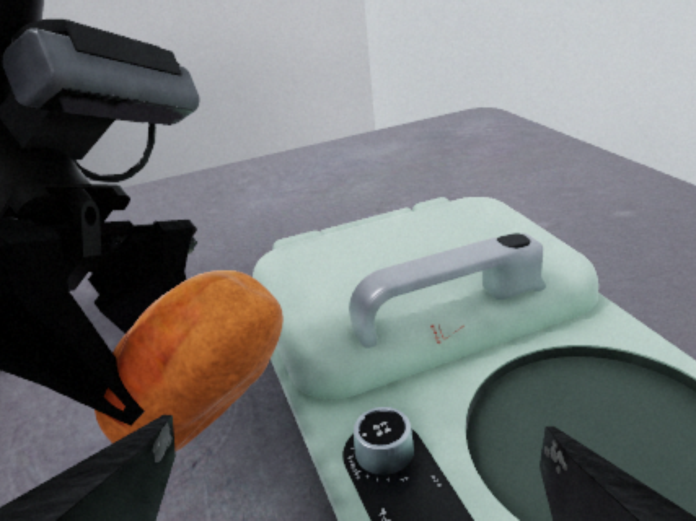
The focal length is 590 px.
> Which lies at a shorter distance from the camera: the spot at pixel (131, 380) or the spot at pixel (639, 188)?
The spot at pixel (131, 380)
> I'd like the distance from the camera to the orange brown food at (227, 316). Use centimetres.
22.3 cm
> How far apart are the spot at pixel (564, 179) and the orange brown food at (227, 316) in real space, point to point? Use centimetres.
64.3 cm
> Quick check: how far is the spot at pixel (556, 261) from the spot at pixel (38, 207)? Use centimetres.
33.9 cm
